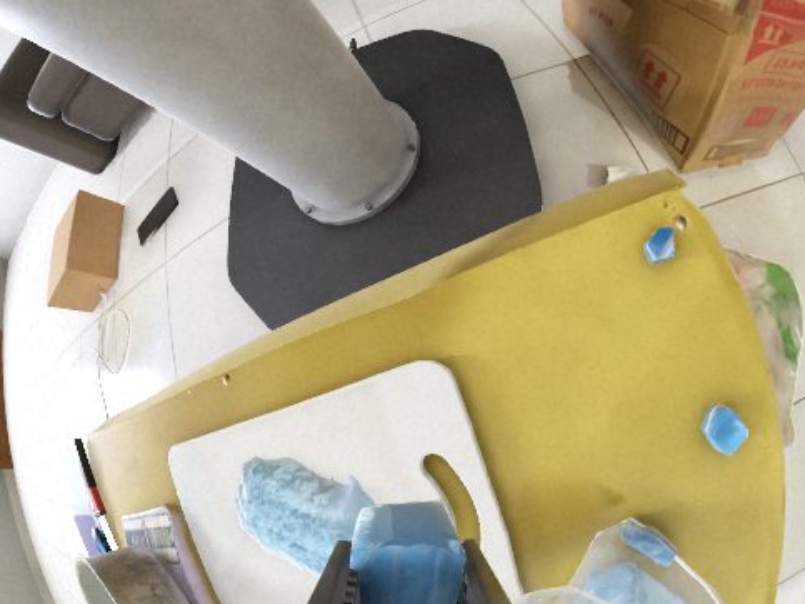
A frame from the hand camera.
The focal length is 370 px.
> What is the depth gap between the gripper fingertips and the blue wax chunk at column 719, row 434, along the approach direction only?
53 mm
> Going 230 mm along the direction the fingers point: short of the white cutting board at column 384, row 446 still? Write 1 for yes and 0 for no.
0
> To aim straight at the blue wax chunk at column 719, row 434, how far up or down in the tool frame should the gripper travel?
up by 14 mm
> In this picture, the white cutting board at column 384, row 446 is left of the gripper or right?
left
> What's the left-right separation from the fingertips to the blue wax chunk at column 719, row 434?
right by 174 mm
